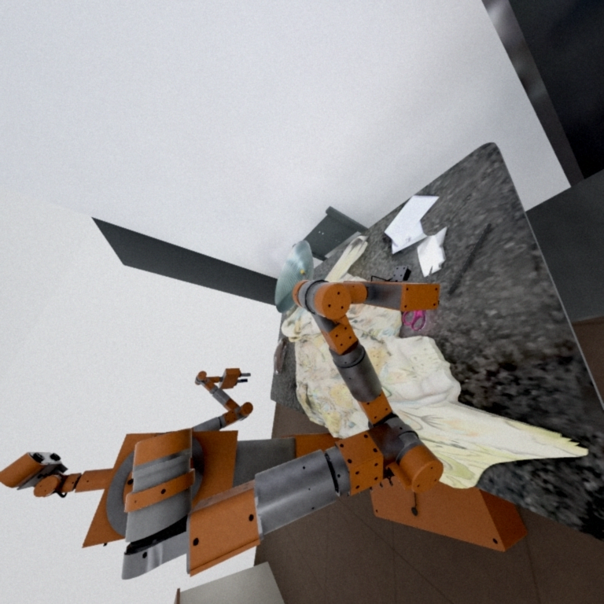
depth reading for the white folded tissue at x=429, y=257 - 56.8 centimeters
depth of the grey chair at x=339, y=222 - 101.4 centimeters
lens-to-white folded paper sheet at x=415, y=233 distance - 63.7 centimeters
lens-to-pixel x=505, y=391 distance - 37.2 centimeters
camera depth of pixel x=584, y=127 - 61.4 centimeters
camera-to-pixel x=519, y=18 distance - 45.0 centimeters
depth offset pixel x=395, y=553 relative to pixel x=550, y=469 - 78.9 centimeters
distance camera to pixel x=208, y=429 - 90.8 centimeters
